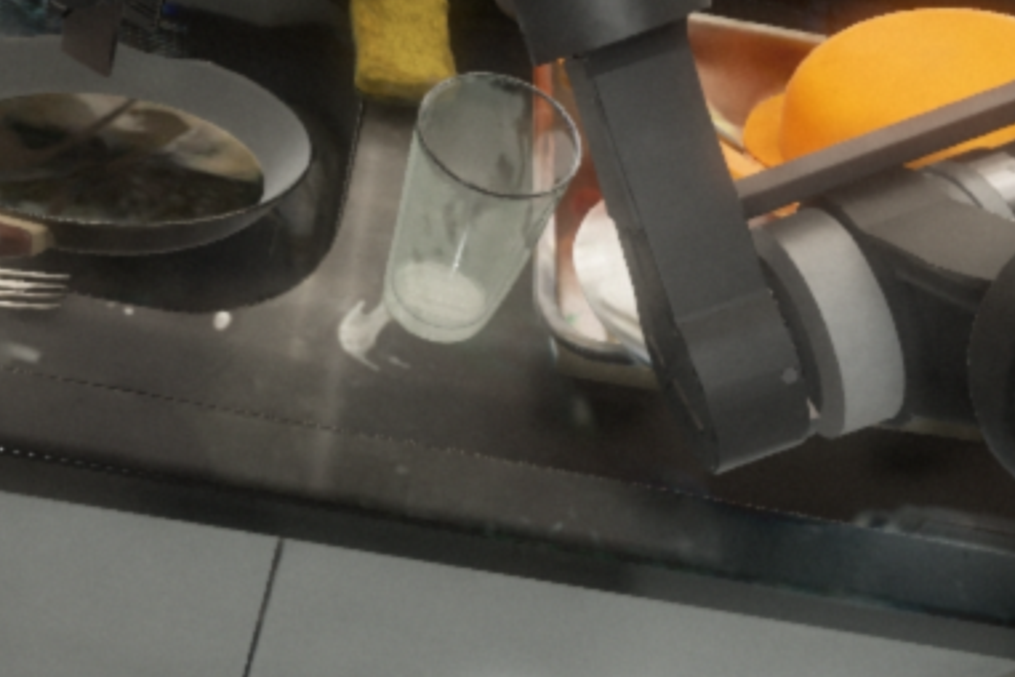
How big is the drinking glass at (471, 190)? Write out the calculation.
Real size ≈ 14.2 cm
Opposite edges: (403, 327), (526, 82)
Size in pixels = sqrt((526 - 403)^2 + (327 - 82)^2) = 274 px
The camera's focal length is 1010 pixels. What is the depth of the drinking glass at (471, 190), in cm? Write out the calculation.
Distance from the camera = focal length * real size / size in pixels = 1010 * 14.2 / 274 = 52.3 cm
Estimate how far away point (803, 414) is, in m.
0.325
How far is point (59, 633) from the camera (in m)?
0.691
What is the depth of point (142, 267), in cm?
71.3
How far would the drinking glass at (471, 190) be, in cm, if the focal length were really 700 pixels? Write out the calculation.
Distance from the camera = focal length * real size / size in pixels = 700 * 14.2 / 274 = 36.3 cm
